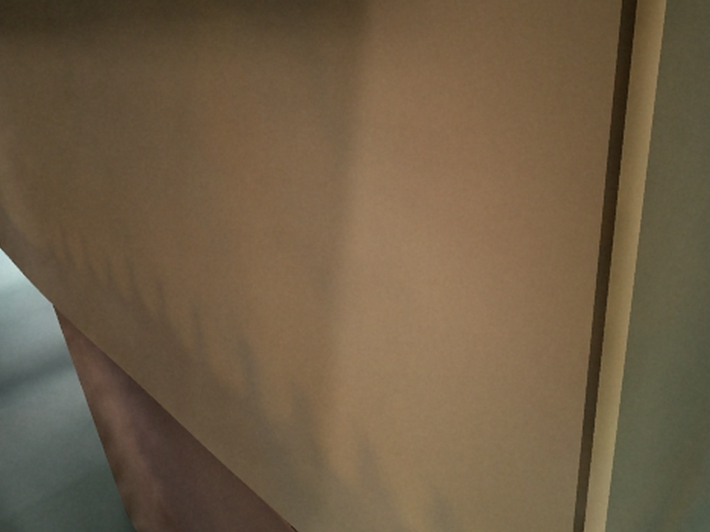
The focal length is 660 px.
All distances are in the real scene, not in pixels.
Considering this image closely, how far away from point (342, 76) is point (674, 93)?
78mm

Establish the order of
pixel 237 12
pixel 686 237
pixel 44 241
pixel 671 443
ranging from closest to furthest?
pixel 686 237 → pixel 671 443 → pixel 237 12 → pixel 44 241

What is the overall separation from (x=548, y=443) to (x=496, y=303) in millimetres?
33

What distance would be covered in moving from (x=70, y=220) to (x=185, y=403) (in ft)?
0.435

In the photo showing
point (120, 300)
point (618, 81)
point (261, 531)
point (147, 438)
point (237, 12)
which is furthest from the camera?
point (147, 438)

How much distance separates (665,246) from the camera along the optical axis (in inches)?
5.16

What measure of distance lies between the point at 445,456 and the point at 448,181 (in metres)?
0.077

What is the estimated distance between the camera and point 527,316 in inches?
5.57

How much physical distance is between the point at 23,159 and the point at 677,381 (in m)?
0.393

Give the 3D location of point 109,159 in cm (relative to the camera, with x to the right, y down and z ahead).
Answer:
(-11.0, -4.8, 30.1)

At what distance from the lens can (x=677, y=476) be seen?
175mm

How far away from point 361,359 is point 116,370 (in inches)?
12.81

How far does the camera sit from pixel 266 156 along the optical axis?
201mm

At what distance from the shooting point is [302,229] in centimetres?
19.8

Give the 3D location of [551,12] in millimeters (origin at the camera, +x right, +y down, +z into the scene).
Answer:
(35, -45, 117)

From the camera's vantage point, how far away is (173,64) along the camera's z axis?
8.94 inches

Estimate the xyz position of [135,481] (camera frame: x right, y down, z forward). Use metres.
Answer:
(-0.191, 0.188, 0.587)

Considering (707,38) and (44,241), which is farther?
(44,241)

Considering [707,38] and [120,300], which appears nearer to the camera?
[707,38]

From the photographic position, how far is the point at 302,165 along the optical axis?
188mm

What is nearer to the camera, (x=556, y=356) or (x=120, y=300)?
(x=556, y=356)

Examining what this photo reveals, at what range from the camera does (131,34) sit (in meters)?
0.244

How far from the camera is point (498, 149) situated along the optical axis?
0.441 feet
